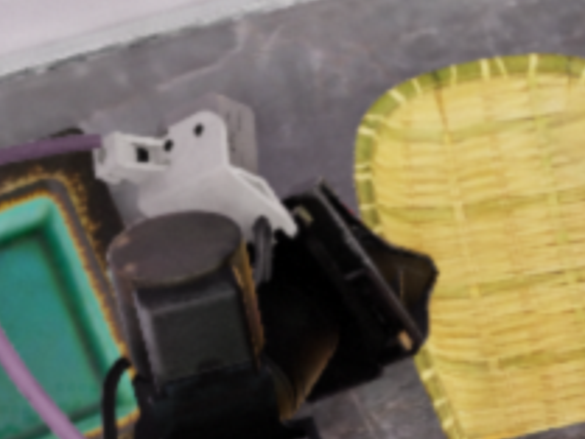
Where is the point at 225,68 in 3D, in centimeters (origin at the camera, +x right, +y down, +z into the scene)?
(-4.2, -9.4, 106.7)

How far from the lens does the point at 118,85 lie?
3.480ft

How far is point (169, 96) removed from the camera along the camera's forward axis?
1.059 m

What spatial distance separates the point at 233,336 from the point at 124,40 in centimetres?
44.9

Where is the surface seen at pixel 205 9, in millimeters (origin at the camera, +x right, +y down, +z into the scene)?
(-55, -135, 1099)

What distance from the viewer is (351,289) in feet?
2.610

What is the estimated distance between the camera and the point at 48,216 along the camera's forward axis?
39.90 inches

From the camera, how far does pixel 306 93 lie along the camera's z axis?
1.062 meters

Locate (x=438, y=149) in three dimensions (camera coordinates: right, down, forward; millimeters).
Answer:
(81, -39, 944)

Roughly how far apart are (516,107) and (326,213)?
19.6cm

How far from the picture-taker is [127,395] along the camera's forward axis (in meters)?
0.975

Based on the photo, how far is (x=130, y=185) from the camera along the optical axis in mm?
1038

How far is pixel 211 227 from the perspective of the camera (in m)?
0.709

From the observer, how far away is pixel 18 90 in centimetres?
105.8

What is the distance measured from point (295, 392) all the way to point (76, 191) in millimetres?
297
